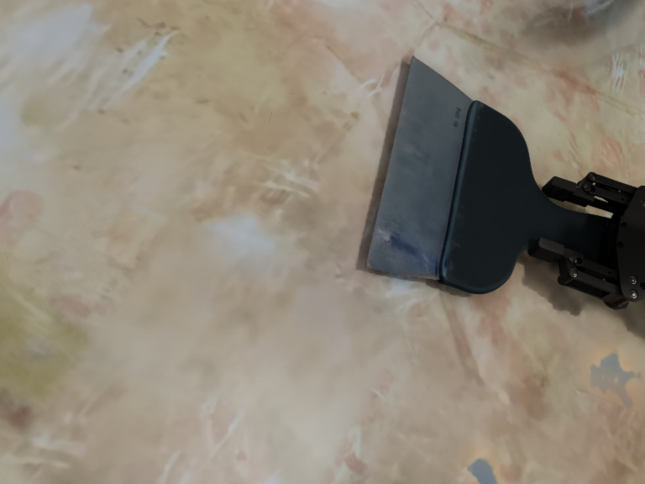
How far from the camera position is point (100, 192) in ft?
1.238

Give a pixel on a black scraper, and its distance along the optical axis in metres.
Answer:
(469,187), 0.487 metres

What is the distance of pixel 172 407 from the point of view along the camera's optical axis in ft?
1.199

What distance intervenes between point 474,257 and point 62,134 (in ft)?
0.875

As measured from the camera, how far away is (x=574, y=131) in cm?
58.2

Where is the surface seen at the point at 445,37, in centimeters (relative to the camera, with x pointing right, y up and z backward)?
(9.4, 15.6, -53.7)

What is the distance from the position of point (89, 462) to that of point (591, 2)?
0.569 m

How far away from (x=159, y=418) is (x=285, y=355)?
0.080 m

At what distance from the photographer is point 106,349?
0.357m

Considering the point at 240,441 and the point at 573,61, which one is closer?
the point at 240,441

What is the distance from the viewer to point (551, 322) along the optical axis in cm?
51.2

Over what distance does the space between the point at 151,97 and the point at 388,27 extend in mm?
194

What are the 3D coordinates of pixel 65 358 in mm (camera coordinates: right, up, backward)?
(-126, -57, -347)

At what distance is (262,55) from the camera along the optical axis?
451mm

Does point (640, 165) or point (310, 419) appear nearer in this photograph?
point (310, 419)

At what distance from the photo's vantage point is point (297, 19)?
47.3cm

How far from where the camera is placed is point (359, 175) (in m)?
0.464

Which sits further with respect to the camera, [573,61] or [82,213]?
[573,61]
